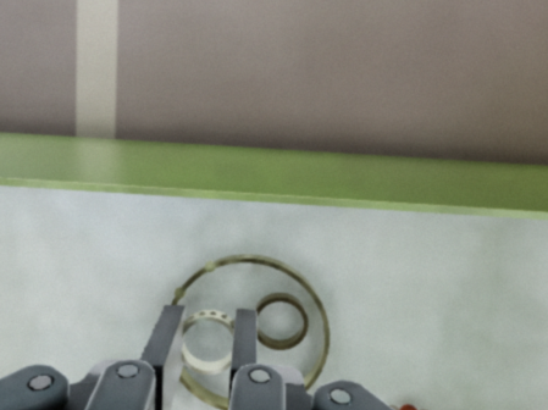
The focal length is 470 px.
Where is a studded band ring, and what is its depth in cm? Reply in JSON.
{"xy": [223, 364], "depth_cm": 15.5}
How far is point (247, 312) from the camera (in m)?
0.151
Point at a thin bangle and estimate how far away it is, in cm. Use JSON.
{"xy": [308, 383], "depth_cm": 17.2}
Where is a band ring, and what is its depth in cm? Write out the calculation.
Pixel: (276, 295)
Edges: (279, 293), (285, 350)
Span in pixels = sqrt((285 - 279)**2 + (350 - 293)**2) = 57 px
True span ~ 2.1 cm
Distance = focal length * true span / span in pixels = 470 * 2.1 / 57 = 17.3 cm
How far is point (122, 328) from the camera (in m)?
0.176
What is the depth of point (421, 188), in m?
0.110
